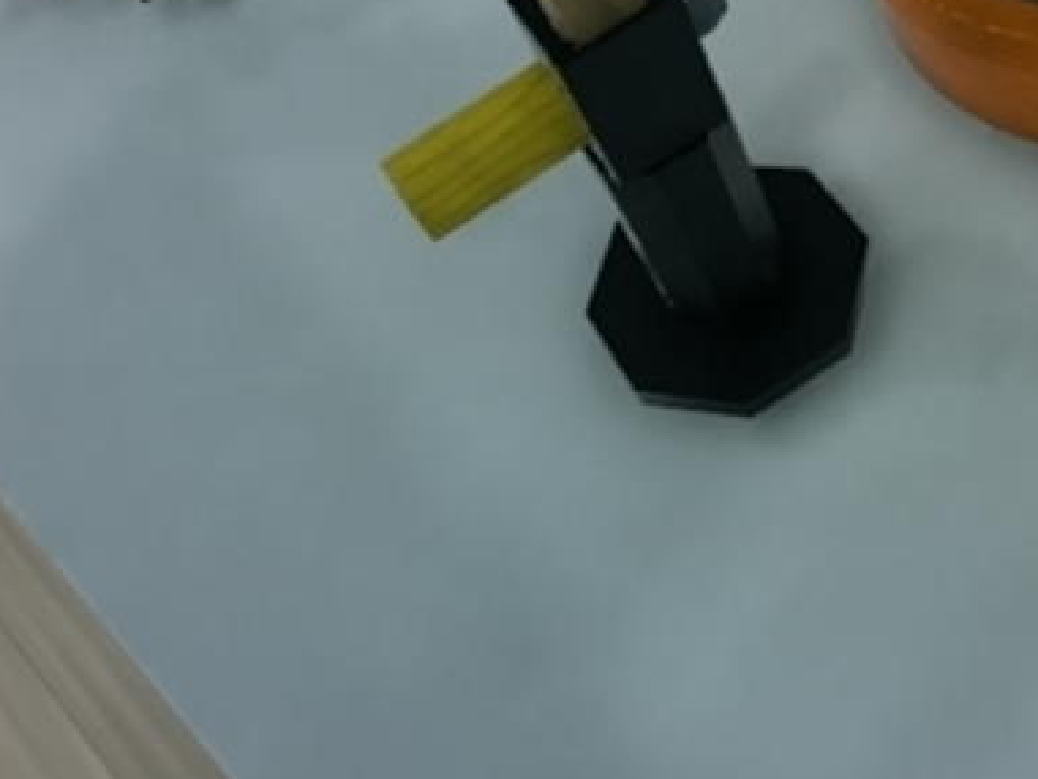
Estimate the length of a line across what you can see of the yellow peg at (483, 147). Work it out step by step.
Physical size ~ 1.4 cm
Opposite edges: (460, 111), (512, 192)
Size in the image = sqrt((512 - 460)**2 + (192 - 111)**2) = 96 px
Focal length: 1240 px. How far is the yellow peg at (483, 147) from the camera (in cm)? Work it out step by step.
Depth = focal length * physical size / size in the image = 1240 * 1.4 / 96 = 18.1 cm
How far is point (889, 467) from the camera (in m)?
0.213
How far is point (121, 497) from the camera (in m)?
0.260
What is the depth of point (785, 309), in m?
0.227
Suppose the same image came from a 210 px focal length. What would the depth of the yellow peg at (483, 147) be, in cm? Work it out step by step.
Depth = focal length * physical size / size in the image = 210 * 1.4 / 96 = 3.1 cm
